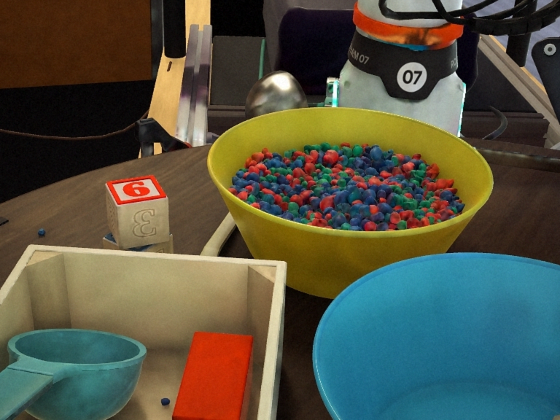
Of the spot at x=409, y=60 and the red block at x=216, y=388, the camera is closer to the red block at x=216, y=388.
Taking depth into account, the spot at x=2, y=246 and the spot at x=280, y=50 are 24.5 in apart.
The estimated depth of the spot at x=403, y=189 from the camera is 20.6 in.
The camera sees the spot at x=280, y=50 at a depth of 42.4 in.
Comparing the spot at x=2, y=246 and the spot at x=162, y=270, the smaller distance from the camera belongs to the spot at x=162, y=270.
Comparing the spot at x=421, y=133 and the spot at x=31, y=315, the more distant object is the spot at x=421, y=133.
